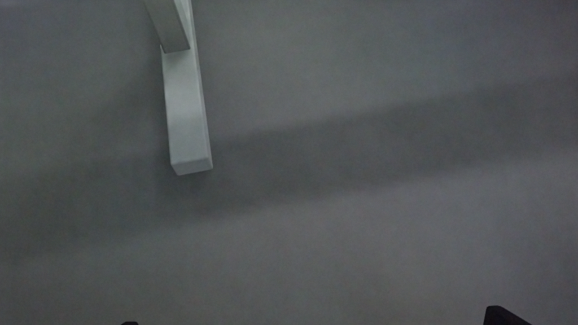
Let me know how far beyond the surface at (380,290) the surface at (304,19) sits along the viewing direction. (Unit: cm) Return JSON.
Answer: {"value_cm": 19.6}
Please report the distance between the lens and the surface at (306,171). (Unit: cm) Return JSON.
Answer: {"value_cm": 63.7}
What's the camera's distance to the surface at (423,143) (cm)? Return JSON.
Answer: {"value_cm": 64.8}
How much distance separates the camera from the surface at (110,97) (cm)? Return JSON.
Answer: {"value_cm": 70.5}
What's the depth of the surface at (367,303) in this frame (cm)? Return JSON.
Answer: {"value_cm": 55.5}
